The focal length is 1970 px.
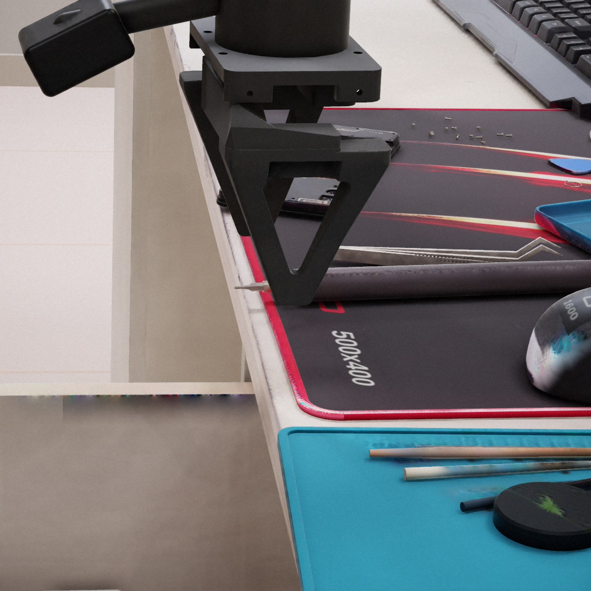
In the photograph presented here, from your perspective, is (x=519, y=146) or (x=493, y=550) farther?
(x=519, y=146)

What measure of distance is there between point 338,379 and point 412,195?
11.05 inches

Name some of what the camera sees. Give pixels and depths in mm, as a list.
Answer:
- black round disc (545, 514): 739 mm
- grey screwdriver (335, 289): 957 mm
- brown stick (481, 451): 799 mm
- black rod (468, 507): 753 mm

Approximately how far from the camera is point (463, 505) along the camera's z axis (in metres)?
0.753

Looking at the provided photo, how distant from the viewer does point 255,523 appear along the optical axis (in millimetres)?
991

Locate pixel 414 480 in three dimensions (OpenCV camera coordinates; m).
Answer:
(0.047, 0.073, 0.779)

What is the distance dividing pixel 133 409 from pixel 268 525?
0.094 meters

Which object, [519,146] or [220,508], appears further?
[519,146]

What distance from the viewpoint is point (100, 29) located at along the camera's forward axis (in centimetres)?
79.6

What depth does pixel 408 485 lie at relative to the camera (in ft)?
2.539

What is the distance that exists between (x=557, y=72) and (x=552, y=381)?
0.555 metres

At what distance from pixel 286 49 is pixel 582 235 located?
297mm

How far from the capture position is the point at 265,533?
99.4 cm

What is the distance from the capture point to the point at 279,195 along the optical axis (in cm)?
90.6

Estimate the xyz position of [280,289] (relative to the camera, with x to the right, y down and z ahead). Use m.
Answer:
(-0.006, -0.003, 0.820)

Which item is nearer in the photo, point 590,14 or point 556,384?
point 556,384

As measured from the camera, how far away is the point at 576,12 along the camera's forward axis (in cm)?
150.6

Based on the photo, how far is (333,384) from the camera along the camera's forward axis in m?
0.869
